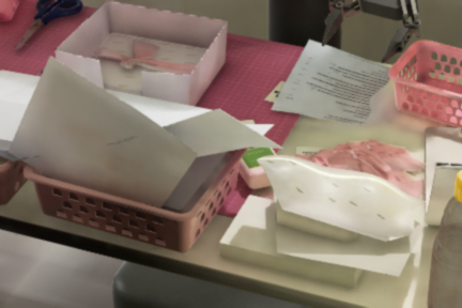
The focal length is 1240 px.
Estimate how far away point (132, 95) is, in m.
1.79
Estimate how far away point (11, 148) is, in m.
1.62
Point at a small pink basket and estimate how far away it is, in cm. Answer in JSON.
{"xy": [436, 96], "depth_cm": 190.0}
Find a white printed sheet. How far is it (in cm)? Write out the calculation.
Pixel: (318, 93)
Endpoints: (289, 74), (369, 102)
Size in the image = √((369 − 289)² + (102 − 74)²) = 85 px
Real size ≈ 13.3 cm
Depth = focal length × real size ÷ size in the image = 1240 × 13.3 ÷ 85 = 194.0 cm
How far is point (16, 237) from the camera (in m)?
2.80
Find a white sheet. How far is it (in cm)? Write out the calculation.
Pixel: (70, 123)
Endpoints: (29, 103), (171, 192)
Size in the image = √((171 − 29)² + (192 − 103)²) = 168 px
Real size ≈ 20.8 cm
Depth = focal length × real size ÷ size in the image = 1240 × 20.8 ÷ 168 = 153.5 cm
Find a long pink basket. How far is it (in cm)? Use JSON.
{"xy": [186, 232], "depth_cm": 157.2}
